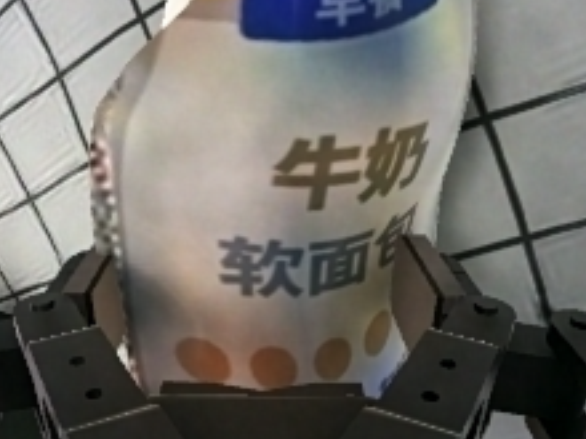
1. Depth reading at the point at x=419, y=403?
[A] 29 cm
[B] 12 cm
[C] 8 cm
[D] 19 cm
C
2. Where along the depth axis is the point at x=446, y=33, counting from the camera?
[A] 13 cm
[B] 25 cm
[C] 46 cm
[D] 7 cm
A
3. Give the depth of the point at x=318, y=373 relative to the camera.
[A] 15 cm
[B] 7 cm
A
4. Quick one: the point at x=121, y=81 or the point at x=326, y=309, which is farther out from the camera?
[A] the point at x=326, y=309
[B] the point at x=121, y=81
A
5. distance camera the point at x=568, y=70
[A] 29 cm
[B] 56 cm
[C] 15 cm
C
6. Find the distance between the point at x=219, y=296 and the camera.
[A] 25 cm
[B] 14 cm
B
